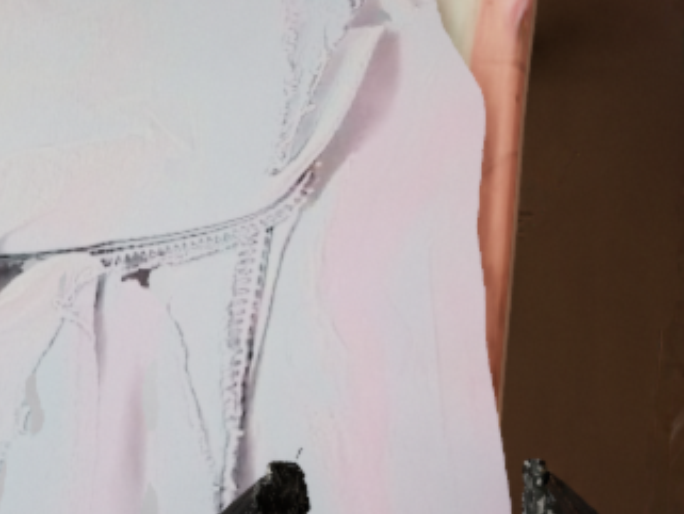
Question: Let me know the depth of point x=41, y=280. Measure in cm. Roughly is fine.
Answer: 20 centimetres

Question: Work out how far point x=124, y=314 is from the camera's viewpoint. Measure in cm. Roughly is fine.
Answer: 19 centimetres

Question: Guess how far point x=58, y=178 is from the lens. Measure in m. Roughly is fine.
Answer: 0.21 metres

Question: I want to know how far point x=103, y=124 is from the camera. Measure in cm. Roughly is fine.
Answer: 21 centimetres

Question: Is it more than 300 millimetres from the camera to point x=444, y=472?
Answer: No

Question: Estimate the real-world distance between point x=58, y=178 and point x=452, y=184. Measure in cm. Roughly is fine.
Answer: 15 centimetres

